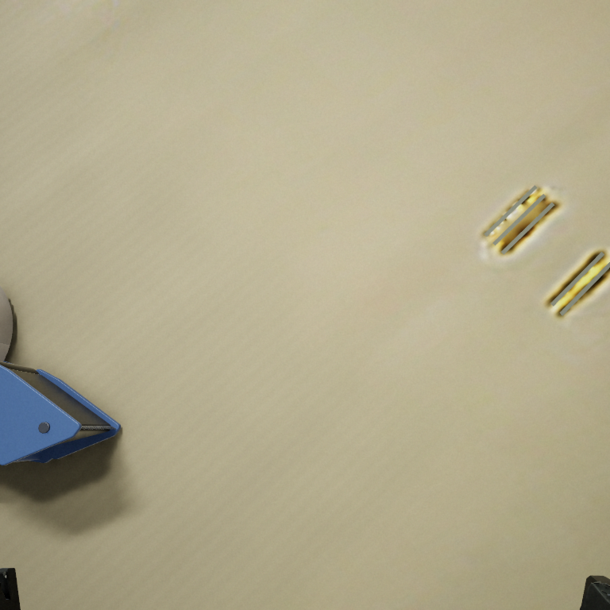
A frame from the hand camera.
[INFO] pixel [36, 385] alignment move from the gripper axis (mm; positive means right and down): [-127, 49]
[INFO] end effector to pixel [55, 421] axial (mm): 144
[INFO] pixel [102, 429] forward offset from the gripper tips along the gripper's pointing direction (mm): 173
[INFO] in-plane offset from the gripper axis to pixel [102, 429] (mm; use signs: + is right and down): [-100, 74]
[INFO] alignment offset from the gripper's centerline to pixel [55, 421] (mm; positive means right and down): [-107, 52]
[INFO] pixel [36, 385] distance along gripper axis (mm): 171
